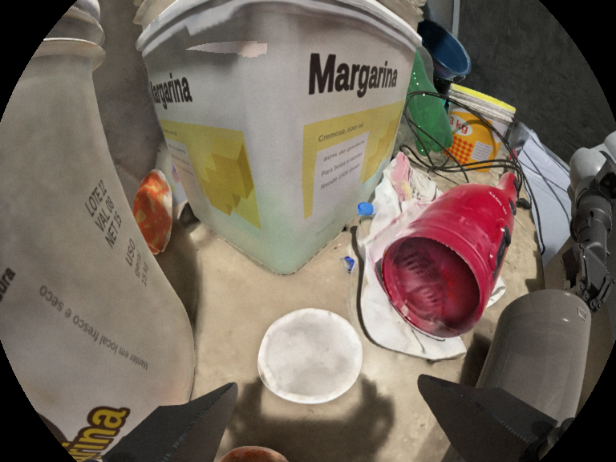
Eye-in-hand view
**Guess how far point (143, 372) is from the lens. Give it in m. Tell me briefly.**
I'd say 0.087 meters.

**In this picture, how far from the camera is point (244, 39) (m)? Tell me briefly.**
Estimated at 0.082 meters.

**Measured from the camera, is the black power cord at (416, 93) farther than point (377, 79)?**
yes

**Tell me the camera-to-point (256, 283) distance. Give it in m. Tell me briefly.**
It's roughly 0.231 meters from the lens.

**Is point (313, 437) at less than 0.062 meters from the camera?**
no

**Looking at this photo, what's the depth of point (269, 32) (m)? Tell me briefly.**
Maybe 0.079 meters.

